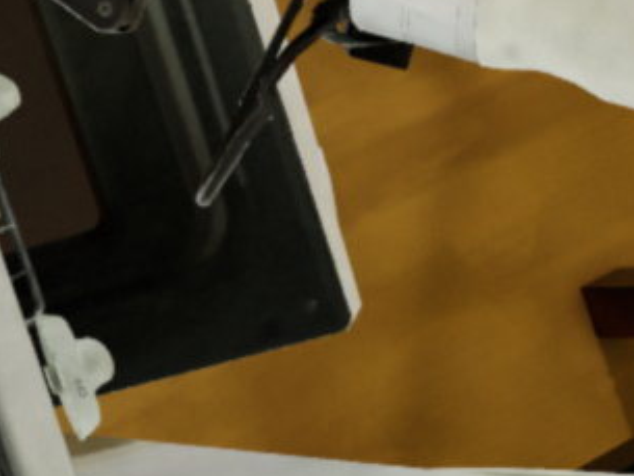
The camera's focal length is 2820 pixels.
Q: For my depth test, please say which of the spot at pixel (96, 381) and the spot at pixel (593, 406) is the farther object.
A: the spot at pixel (593, 406)
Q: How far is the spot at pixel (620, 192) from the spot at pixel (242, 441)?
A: 0.46 m
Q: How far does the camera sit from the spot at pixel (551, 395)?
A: 2.55 m
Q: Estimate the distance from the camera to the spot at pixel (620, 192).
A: 2.60 m
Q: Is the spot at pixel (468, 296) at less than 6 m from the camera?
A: yes
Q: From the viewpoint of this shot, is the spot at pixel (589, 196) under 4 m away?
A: yes
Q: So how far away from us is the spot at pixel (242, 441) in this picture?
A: 2.37 m
